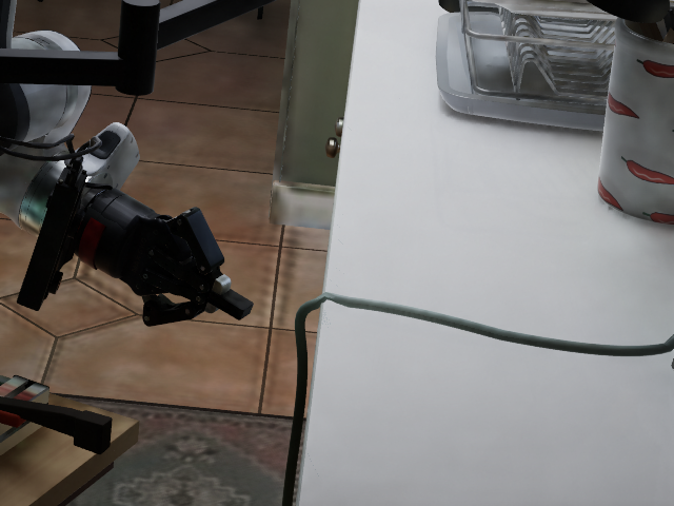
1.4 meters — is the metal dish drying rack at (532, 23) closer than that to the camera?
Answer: No
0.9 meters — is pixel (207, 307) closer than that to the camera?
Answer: No
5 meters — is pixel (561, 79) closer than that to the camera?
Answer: Yes
